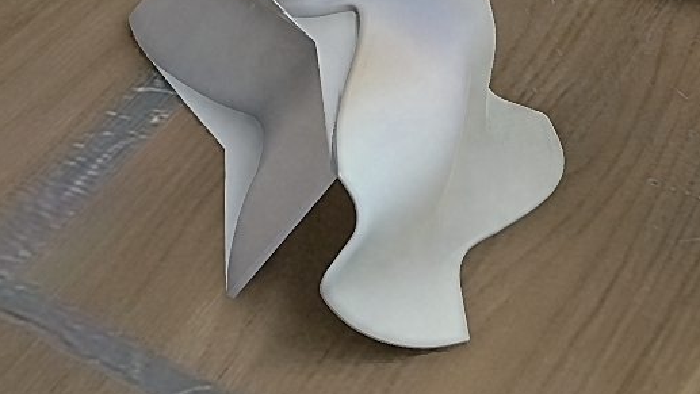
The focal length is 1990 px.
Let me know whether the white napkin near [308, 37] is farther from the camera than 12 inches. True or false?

True.

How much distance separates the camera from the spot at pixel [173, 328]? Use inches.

The distance from the camera to the spot at pixel [173, 328] is 28.8 inches.

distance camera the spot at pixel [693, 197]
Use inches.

From the viewpoint of this photo, the spot at pixel [693, 197] is 33.6 inches away.

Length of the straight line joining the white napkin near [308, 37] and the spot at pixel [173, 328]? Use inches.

The estimated distance from the spot at pixel [173, 328] to the white napkin near [308, 37] is 5.2 inches.

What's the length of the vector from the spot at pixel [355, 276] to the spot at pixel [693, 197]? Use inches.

The straight-line distance between the spot at pixel [355, 276] and the spot at pixel [693, 197] is 8.3 inches.

